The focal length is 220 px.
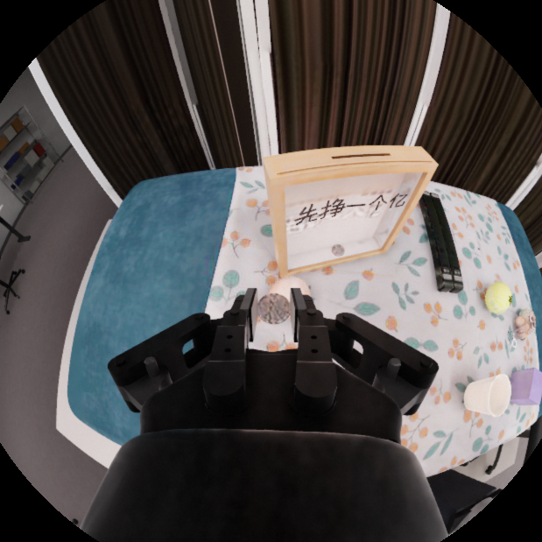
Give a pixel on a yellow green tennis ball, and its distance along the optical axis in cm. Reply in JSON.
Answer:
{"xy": [497, 290], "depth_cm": 27.7}

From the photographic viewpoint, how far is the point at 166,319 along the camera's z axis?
1.227ft

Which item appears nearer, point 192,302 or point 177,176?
point 192,302

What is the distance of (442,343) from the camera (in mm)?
304

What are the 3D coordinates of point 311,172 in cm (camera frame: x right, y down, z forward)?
(3.9, -9.4, 19.5)

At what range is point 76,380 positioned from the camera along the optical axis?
0.32 metres

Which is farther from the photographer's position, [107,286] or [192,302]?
[107,286]

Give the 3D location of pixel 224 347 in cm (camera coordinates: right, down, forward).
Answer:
(-1.7, 2.8, 7.6)

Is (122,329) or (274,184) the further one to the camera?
(122,329)

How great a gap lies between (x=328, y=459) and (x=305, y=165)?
221 millimetres

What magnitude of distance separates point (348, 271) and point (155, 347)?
1.188 ft

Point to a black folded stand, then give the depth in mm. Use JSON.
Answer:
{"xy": [432, 209], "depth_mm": 406}

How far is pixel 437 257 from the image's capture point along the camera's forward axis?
0.36 m

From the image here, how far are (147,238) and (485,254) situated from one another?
2.798ft

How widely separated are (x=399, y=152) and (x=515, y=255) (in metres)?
0.60

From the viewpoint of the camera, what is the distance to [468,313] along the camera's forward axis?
319mm

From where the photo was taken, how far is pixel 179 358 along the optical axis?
89mm

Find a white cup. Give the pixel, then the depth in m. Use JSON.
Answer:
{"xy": [475, 397], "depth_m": 0.215}

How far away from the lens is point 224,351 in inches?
2.88

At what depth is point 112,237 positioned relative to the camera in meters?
0.49
